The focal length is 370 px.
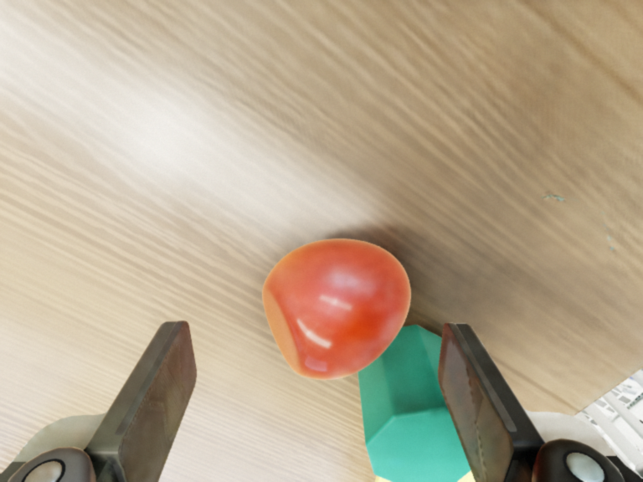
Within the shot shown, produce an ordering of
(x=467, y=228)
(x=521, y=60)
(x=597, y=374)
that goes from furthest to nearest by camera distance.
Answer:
1. (x=597, y=374)
2. (x=467, y=228)
3. (x=521, y=60)

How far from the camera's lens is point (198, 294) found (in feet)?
0.462

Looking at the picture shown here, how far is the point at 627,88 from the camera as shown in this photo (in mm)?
108

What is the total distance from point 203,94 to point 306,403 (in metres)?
0.132

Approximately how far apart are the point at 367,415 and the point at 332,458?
77mm

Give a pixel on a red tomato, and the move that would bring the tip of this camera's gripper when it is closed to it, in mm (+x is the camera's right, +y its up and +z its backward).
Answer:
(339, 309), offset (6, 9, 11)

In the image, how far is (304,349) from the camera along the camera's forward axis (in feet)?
0.324

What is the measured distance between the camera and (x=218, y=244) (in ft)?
0.431

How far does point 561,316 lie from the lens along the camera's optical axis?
0.473 ft

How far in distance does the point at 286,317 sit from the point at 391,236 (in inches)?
1.98

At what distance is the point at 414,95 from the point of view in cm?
11.0

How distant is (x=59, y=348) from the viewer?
153mm

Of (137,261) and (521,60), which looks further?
(137,261)

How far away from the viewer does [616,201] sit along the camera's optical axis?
12.4 centimetres

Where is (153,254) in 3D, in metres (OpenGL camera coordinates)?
(-0.061, -0.005, -0.133)

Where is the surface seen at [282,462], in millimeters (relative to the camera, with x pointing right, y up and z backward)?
(-19, -110, -183)

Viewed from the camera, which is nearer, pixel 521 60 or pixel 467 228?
pixel 521 60

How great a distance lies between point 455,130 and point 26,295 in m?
0.166
